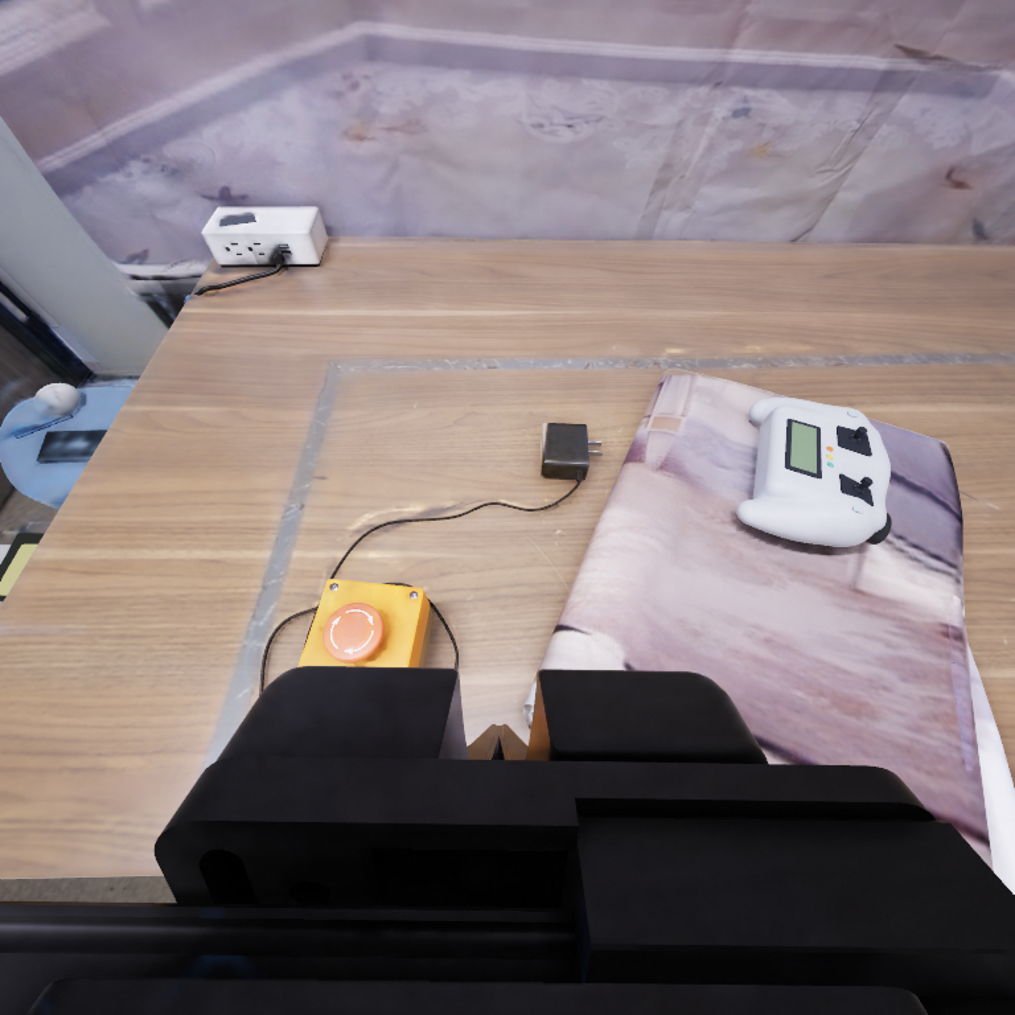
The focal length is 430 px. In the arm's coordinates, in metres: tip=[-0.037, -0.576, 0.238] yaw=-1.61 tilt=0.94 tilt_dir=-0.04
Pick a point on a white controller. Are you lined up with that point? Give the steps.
White controller: pixel (829, 483)
Where the gripper would land, going straight down: (498, 751)
Gap right in the picture: about 0.254 m
Gap up in the picture: about 0.182 m
Picture right, in the arm's axes = (cos(yaw), sin(yaw)) = (cos(-1.61), sin(-1.61)) = (-0.039, -0.999)
Picture up, in the arm's axes = (-sin(yaw), cos(yaw)) = (0.999, -0.039)
Move = gap right * picture right + gap up * picture up = 0.254 * (-0.039, -0.999) + 0.182 * (0.999, -0.039) = (0.172, -0.261) m
New position = tip + move = (-0.037, -0.576) + (0.172, -0.261) = (0.135, -0.837) m
Length of the move = sqrt(0.172^2 + (-0.261)^2) = 0.313 m
Lined up (within 0.02 m)? 0.313 >= 0.02, so no
